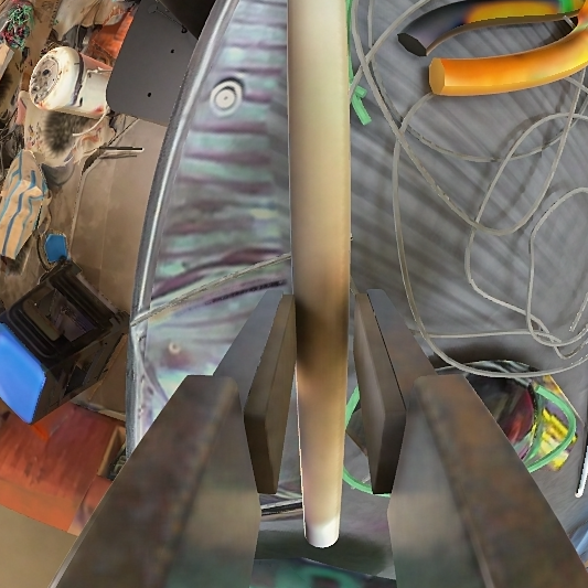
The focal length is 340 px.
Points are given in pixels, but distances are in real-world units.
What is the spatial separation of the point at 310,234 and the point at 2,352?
1311 mm

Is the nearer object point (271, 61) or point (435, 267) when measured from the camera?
point (271, 61)

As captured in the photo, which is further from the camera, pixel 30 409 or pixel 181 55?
pixel 30 409

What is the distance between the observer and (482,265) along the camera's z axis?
0.489 ft

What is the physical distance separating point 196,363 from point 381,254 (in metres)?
0.114

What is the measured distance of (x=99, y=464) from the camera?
1319 millimetres

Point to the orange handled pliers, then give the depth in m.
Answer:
(506, 66), 0.095 m

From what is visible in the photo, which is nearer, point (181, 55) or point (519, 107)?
point (519, 107)

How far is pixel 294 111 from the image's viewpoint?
7.0 cm

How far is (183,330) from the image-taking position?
0.175m

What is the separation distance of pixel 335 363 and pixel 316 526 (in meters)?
0.076

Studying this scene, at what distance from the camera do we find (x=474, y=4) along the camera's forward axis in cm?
9.4

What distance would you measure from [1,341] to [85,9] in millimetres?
1250

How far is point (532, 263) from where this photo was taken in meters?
0.125

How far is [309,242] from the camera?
77 mm

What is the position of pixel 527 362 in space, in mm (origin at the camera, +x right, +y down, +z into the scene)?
(138, 40, 164)

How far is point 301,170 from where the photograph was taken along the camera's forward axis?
7.3 centimetres

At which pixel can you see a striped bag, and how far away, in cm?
(29, 183), 104.5 cm

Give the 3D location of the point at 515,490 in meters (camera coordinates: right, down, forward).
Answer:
(0.018, 0.016, 0.020)

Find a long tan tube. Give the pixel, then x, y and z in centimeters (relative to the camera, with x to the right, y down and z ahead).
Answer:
(312,131), at (0.4, -3.6, 6.9)

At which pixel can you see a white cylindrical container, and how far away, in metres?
[62, 82], 0.703 metres
